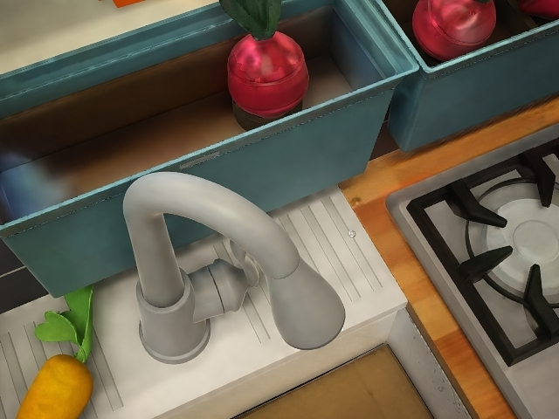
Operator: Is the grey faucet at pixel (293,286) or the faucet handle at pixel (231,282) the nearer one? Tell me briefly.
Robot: That's the grey faucet.
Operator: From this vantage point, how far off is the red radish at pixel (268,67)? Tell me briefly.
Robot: Maybe 0.458 meters.
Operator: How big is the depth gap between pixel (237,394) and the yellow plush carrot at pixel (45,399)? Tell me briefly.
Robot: 0.090 meters farther.
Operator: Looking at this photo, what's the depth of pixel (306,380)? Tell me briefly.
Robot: It's roughly 0.629 meters from the lens.
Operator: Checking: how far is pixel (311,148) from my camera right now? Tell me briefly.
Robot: Somewhere near 0.488 meters.
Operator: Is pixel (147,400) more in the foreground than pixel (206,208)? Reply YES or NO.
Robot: NO
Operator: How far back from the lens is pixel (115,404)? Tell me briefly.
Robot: About 0.523 meters.
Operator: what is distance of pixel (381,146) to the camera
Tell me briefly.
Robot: Pixel (381,146) sits about 0.610 meters away.
